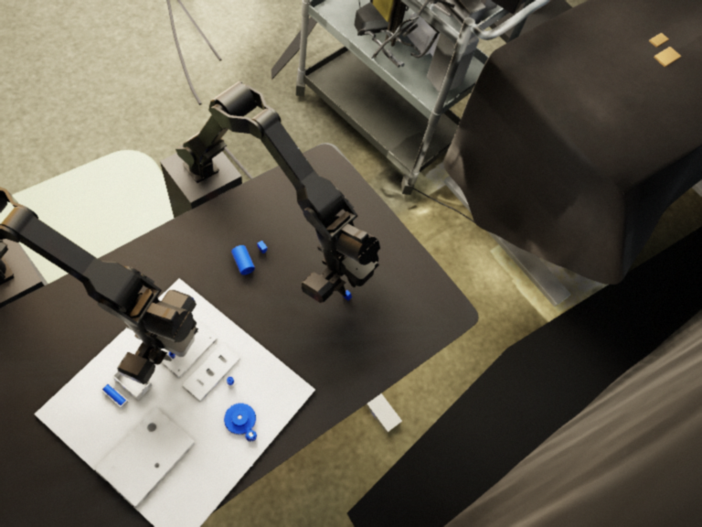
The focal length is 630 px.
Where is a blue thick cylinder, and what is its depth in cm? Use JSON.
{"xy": [244, 257], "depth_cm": 138.4}
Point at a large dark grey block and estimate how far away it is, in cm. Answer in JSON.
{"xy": [545, 183], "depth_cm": 193.5}
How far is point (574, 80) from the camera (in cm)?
186.4
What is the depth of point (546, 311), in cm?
240.7
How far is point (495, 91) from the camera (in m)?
1.930
